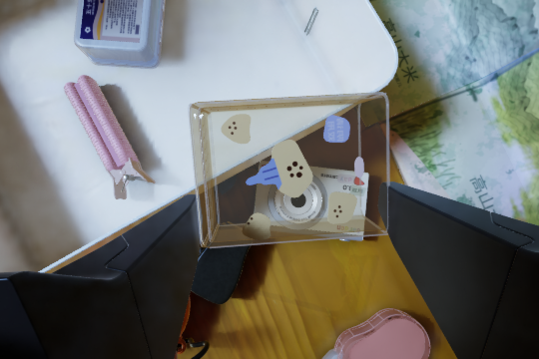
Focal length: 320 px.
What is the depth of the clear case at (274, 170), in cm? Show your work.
Physical size ≈ 6.1 cm
Opposite edges: (193, 175), (390, 164)
Size in pixels = √((390 - 193)² + (175 - 164)²) = 197 px
Distance from the camera = focal length × physical size / size in pixels = 320 × 6.1 / 197 = 9.9 cm
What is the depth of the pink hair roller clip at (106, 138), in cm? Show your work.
Physical size ≈ 9.1 cm
Opposite edges: (76, 83), (129, 180)
Size in pixels = √((129 - 76)² + (180 - 83)²) = 111 px
Distance from the camera = focal length × physical size / size in pixels = 320 × 9.1 / 111 = 26.2 cm
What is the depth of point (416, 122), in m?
0.287
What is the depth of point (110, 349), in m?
0.053
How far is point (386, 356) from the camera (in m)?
0.258
